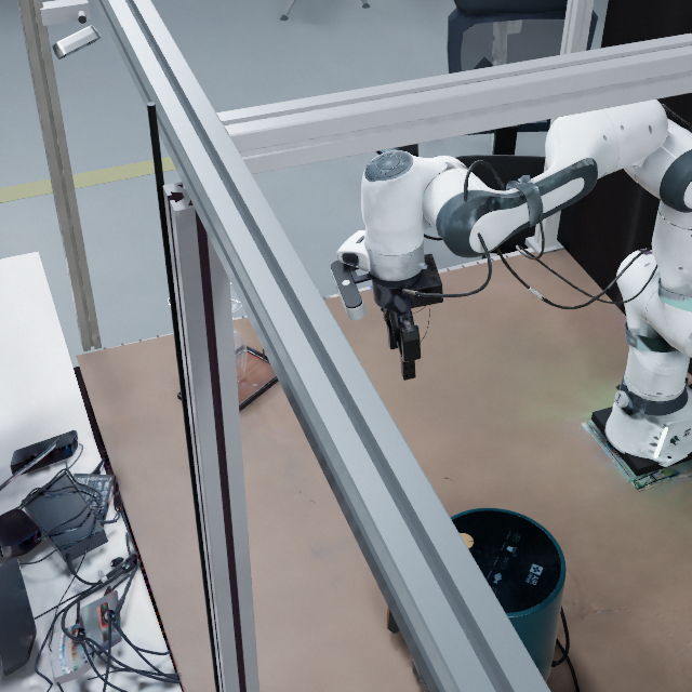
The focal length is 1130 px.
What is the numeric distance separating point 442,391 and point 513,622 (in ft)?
2.626

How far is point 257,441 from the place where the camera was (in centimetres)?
224.1

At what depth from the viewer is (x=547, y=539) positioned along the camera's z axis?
5.652 ft

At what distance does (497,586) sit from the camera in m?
1.652

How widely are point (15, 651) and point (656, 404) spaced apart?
121.9cm

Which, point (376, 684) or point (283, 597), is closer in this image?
point (376, 684)

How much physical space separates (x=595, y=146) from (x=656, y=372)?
0.578m

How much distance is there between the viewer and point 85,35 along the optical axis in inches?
76.21

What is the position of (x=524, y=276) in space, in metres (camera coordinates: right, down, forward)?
(0.425, -0.166, 2.674)

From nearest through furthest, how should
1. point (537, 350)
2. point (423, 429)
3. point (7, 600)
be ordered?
point (7, 600)
point (423, 429)
point (537, 350)

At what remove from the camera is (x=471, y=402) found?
2334 mm

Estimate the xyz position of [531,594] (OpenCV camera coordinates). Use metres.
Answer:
(0.271, 0.362, 1.642)

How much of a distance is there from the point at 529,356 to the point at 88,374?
0.949 m

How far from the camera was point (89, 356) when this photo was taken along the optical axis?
243.6 cm

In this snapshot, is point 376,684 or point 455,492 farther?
point 455,492

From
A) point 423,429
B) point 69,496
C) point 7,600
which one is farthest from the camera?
point 423,429

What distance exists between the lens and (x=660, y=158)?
68.27 inches

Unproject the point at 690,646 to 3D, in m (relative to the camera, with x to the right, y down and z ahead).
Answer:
(0.576, 0.502, 1.881)

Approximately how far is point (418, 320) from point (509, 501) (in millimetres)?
562

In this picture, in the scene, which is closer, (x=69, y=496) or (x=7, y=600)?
(x=7, y=600)

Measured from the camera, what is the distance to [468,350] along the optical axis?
2462 mm

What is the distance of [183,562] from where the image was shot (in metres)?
2.007

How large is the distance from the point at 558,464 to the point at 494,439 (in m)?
0.136
